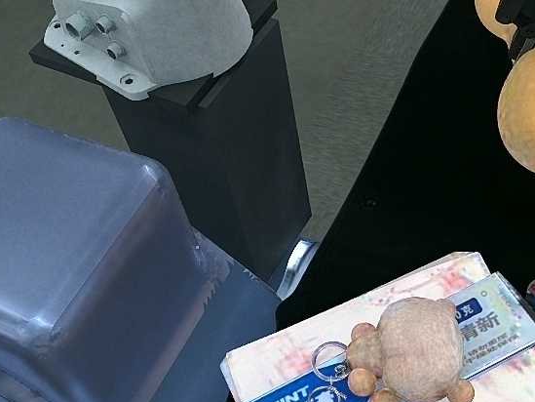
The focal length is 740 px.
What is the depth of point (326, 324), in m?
0.56
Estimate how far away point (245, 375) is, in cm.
54.0
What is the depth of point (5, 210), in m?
0.63
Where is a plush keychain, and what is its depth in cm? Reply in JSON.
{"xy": [429, 337], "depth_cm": 44.0}
